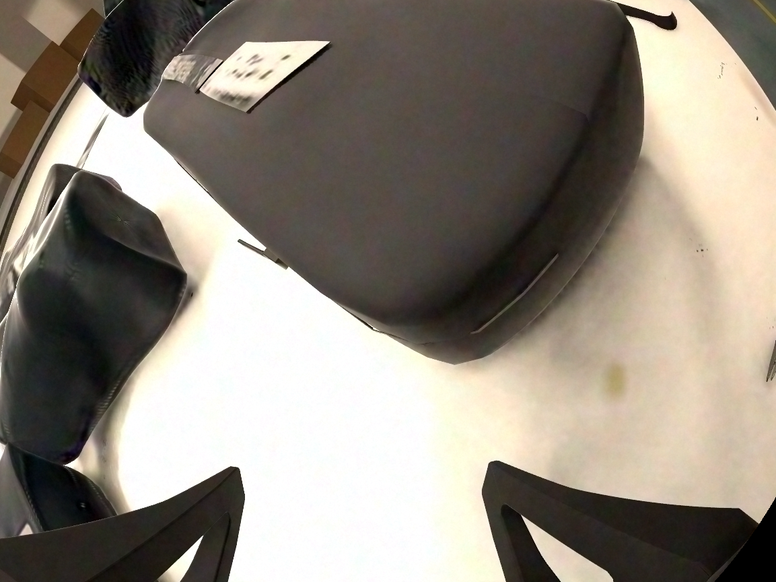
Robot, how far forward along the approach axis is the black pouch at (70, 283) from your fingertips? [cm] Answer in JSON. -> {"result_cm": 9.4}
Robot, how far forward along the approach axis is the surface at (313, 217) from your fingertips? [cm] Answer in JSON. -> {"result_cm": 1.1}
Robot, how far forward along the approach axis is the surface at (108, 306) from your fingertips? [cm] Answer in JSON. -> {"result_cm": 11.9}
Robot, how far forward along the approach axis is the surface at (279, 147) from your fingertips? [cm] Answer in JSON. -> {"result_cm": 3.5}
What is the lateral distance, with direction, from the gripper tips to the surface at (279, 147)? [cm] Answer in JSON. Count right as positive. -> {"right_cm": -2.8}
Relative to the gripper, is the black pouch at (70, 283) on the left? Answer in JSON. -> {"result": true}
